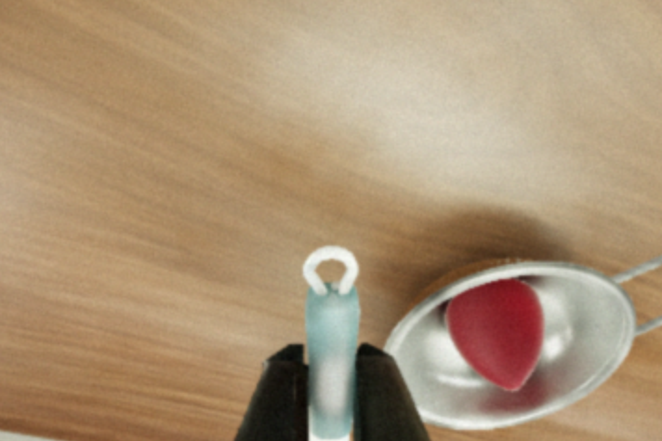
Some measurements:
I need the approach-axis distance from the fingertips to the silver container at 462,395.
A) 60mm
B) 37mm
B)
Move the end effector until it points at the silver container at 462,395 — how far in each direction, sideways and vertical?
A) 66mm left; 69mm up
B) 66mm right; 69mm down
C) 66mm left; 69mm down
D) 66mm right; 69mm up
B)
